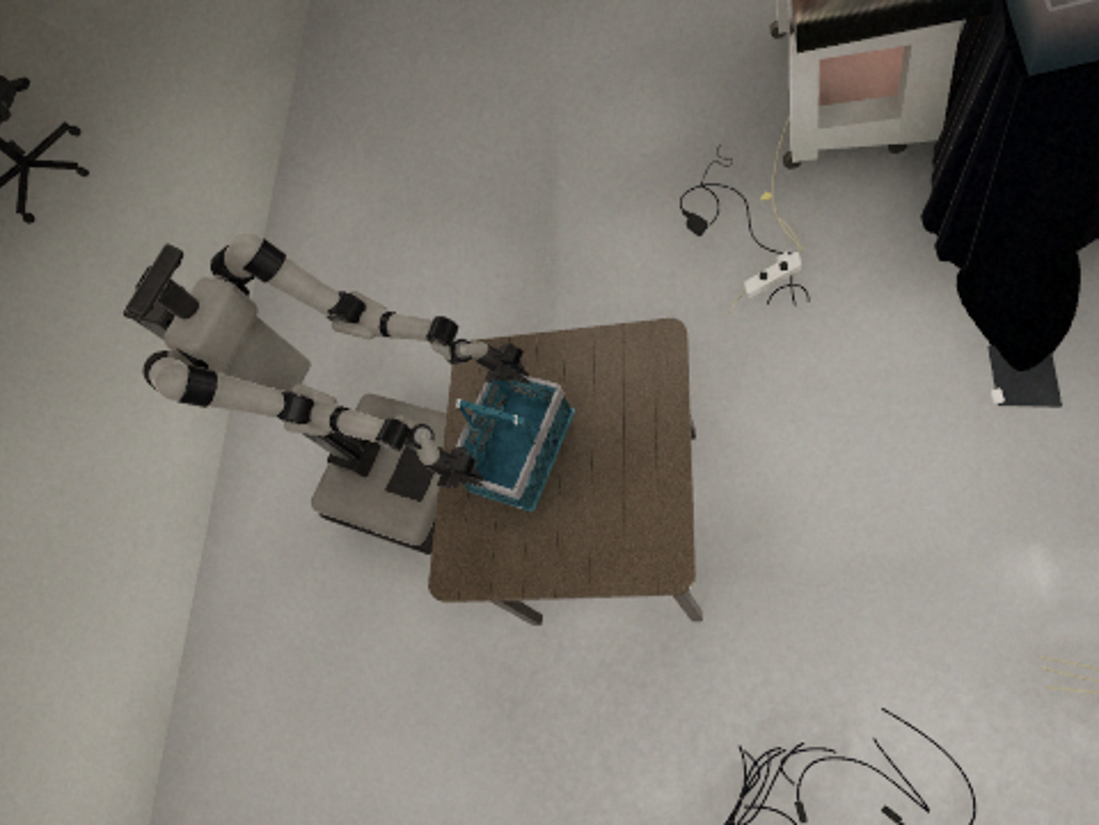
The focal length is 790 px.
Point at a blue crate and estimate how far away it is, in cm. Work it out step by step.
Pixel: (523, 452)
Endpoints: (467, 423), (558, 452)
Size in the image = sqrt((558 - 467)^2 + (452 - 423)^2) = 96 px
True size: about 25.1 cm
Depth = focal length * true size / size in the image = 790 * 25.1 / 96 = 206.6 cm
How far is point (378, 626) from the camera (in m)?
2.74
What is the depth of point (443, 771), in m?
2.49
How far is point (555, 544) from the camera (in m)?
1.99
